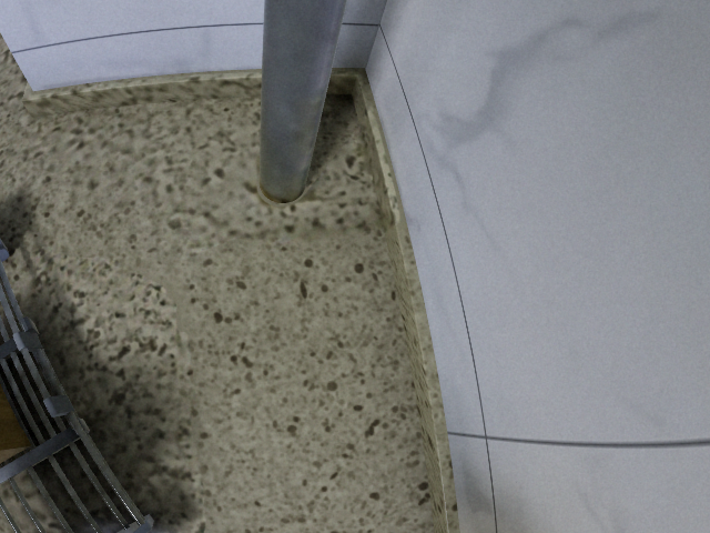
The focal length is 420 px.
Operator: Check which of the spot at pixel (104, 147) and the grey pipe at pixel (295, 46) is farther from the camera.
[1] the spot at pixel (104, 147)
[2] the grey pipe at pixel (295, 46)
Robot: 1
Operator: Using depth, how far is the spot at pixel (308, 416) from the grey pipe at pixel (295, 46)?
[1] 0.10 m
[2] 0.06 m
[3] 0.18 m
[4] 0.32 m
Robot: 4
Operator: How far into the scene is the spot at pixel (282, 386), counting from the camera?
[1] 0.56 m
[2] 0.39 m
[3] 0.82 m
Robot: 2
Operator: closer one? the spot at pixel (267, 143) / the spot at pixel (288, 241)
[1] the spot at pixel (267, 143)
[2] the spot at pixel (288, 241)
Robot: 1
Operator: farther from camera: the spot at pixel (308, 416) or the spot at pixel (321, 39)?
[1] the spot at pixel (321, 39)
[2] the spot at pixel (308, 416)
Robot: 2
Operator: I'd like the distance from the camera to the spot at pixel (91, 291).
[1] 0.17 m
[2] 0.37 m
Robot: 2
